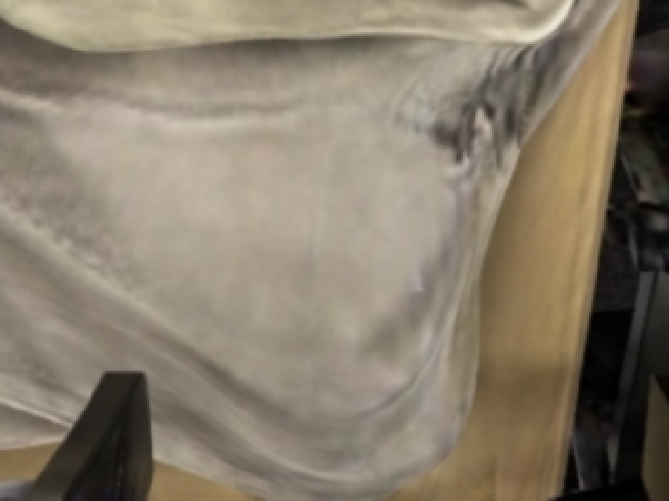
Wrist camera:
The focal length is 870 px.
What's the horizontal offset of the surface at x=8, y=362 from the tool tip in this view?
10.6 cm to the left.
Determine the axial distance between the fingertips and the surface at x=8, y=362.
6.6 cm.
